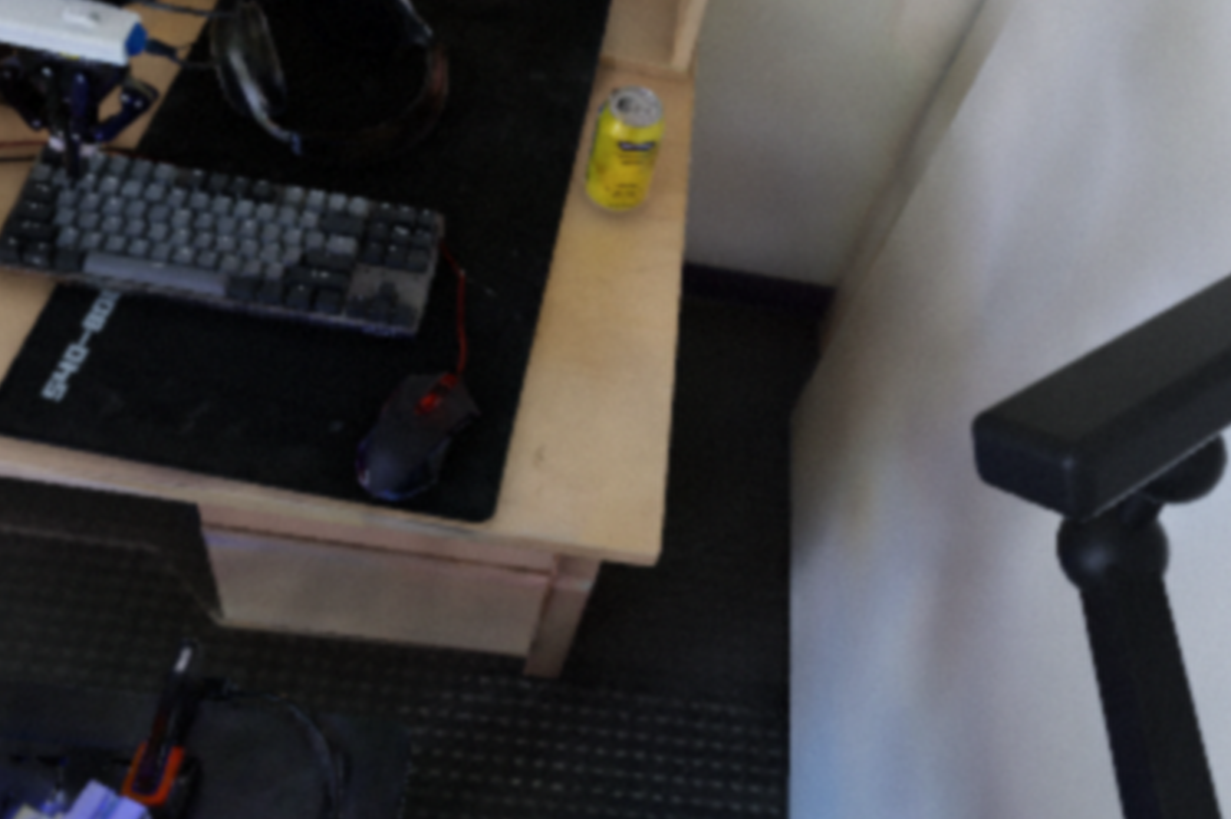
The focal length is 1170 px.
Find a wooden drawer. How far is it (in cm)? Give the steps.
Position in the image: (324, 593)
Edges: (211, 569), (537, 614)
Size in pixels = sqrt((537 - 211)^2 + (614 - 569)^2) = 329 px
Real size ≈ 39.6 cm
Depth = focal length * real size / size in pixels = 1170 * 39.6 / 329 = 140.8 cm
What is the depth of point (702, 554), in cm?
180.8
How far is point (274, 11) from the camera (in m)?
1.25
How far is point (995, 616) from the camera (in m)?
1.07
